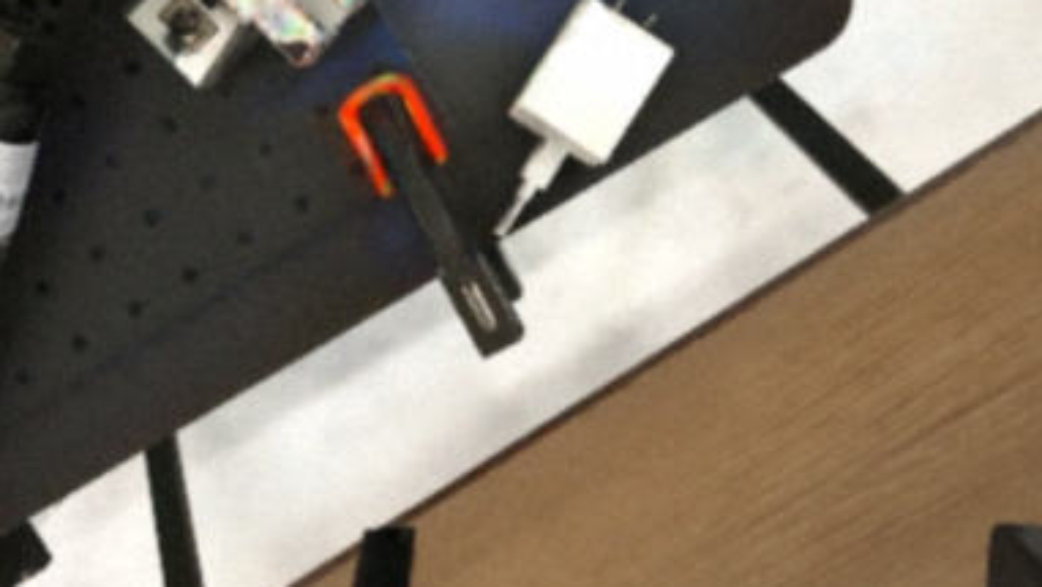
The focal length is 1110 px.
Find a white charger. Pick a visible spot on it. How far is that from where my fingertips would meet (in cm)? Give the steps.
Where the fingertips would meet: at (683, 555), depth ≈ 16.5 cm
White charger: at (623, 58), depth ≈ 39.2 cm
Forward = object depth − fingertip depth = 39.2 − 16.5 = 22.7 cm
Right of the fingertips ≈ 2.5 cm
Down from the fingertips ≈ -10.9 cm
Total distance = √(forward² + right² + down²) = √(22.7² + 2.5² + (-10.9)²) = 25.3 cm
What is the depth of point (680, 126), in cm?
42.0
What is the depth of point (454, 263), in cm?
38.4
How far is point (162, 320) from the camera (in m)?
0.42
